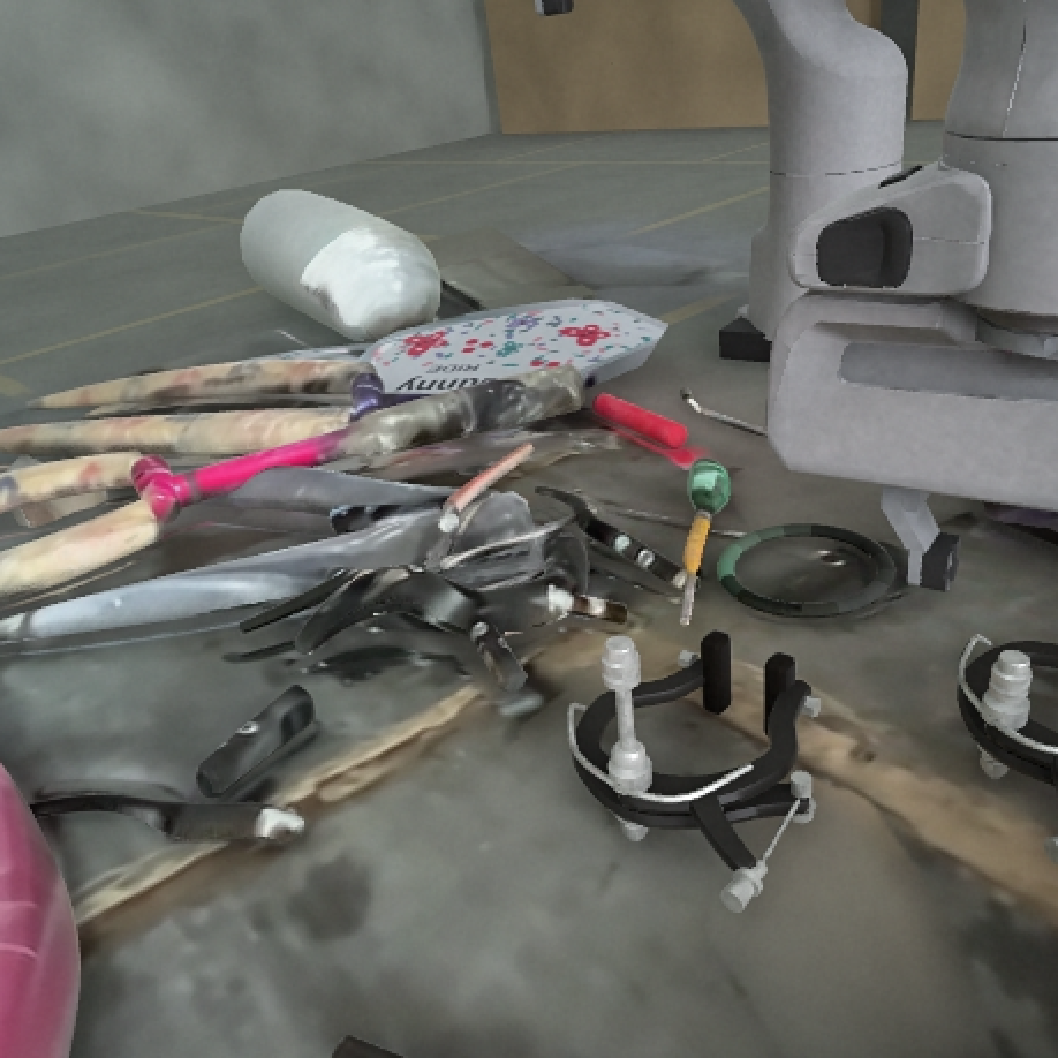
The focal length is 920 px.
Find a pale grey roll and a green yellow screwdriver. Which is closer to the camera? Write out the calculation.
Pale grey roll: at (344, 277), depth ≈ 95.8 cm
Green yellow screwdriver: at (711, 494), depth ≈ 59.6 cm
Depths: 59.6 < 95.8
Answer: green yellow screwdriver
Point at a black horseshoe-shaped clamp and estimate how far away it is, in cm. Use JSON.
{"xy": [980, 685], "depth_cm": 39.7}
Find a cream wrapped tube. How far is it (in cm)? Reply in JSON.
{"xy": [243, 432], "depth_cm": 71.0}
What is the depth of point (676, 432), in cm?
69.9
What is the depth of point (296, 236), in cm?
105.9
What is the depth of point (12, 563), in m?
0.576
